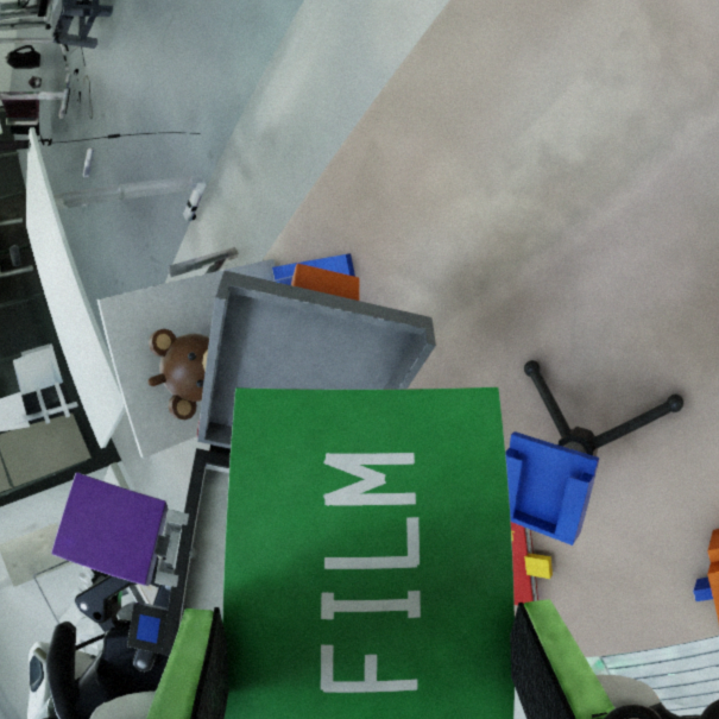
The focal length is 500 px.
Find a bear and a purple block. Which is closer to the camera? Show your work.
Bear: pixel (178, 369), depth ≈ 43.8 cm
Purple block: pixel (128, 529), depth ≈ 21.3 cm
Compare the depths: 21.3 < 43.8
Closer: purple block
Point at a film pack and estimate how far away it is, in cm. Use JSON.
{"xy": [332, 478], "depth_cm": 11.4}
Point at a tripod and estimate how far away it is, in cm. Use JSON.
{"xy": [533, 479], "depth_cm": 28.4}
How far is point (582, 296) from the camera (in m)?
0.34
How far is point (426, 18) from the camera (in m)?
1.27
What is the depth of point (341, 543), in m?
0.11
